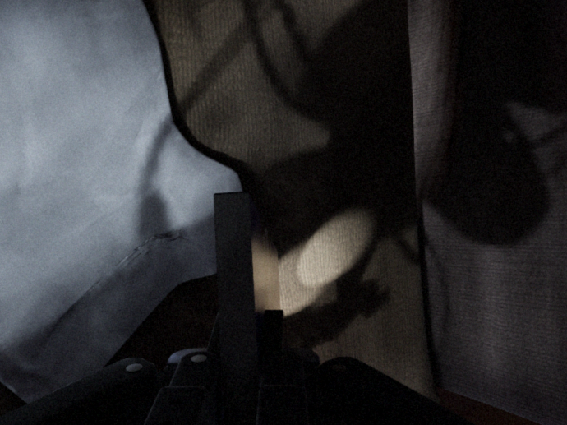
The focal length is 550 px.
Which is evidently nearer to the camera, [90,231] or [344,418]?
[344,418]

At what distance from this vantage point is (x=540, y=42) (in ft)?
1.646

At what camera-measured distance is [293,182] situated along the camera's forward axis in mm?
489

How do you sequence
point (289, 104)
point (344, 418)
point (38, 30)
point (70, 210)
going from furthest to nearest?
point (289, 104), point (70, 210), point (38, 30), point (344, 418)

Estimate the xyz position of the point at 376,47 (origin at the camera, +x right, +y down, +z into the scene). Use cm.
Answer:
(9.1, -16.1, 53.8)

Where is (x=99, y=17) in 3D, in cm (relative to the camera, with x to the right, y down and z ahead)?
(-12.7, -13.4, 38.1)

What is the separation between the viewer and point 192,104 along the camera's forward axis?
0.442 m

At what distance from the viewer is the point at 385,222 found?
0.548 meters

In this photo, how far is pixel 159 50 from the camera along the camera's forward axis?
42.2cm

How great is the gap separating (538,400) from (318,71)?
36.5 cm

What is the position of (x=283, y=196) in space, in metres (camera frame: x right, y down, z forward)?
(0.000, -0.014, 0.489)

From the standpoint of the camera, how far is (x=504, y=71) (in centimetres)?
52.9

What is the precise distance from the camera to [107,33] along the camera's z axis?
38.7cm

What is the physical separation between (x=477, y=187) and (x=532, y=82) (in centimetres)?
11.1

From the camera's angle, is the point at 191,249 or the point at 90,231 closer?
the point at 90,231

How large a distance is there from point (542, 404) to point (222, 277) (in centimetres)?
45.5

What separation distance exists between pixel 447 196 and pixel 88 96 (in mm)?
375

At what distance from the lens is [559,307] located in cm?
49.2

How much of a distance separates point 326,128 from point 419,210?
6.95 inches

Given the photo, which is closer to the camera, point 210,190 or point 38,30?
point 38,30

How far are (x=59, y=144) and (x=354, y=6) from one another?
1.011 feet

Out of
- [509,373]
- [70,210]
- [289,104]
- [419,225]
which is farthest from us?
[419,225]

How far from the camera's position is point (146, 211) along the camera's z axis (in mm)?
412
